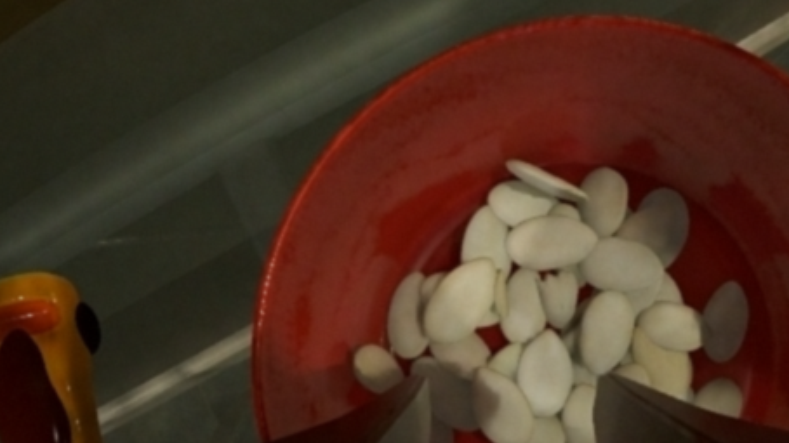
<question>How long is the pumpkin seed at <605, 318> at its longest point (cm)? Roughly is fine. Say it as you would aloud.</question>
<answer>two centimetres</answer>
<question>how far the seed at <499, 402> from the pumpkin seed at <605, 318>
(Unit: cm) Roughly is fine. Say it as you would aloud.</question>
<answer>three centimetres</answer>
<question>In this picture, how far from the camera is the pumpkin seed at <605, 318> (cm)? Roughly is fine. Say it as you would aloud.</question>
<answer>fourteen centimetres</answer>
